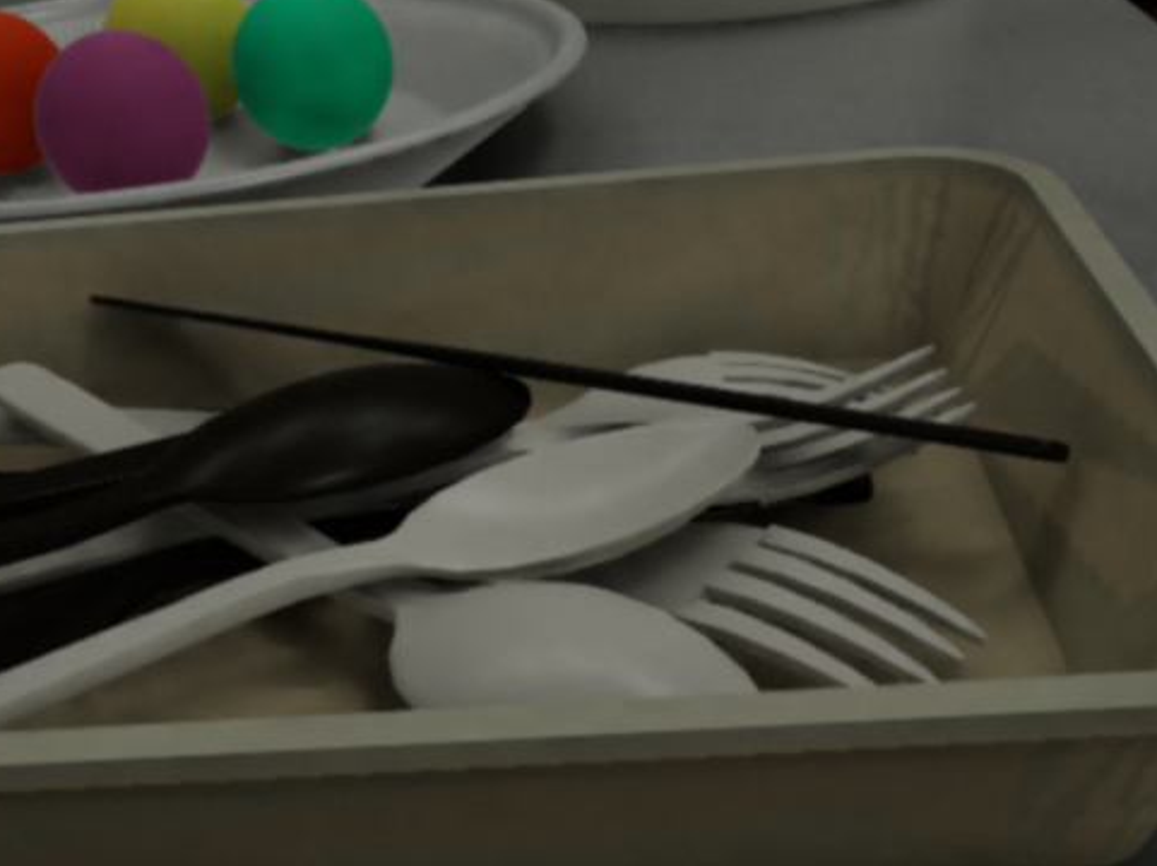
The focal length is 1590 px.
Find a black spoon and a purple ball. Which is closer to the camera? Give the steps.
Black spoon: at (400, 405), depth ≈ 21.4 cm
Purple ball: at (104, 82), depth ≈ 34.4 cm
Comparison: 21.4 < 34.4
Closer: black spoon
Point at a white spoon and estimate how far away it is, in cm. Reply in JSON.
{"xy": [612, 470], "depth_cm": 21.1}
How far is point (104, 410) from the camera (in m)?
0.241
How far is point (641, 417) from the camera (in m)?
0.240
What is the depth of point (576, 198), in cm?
26.2
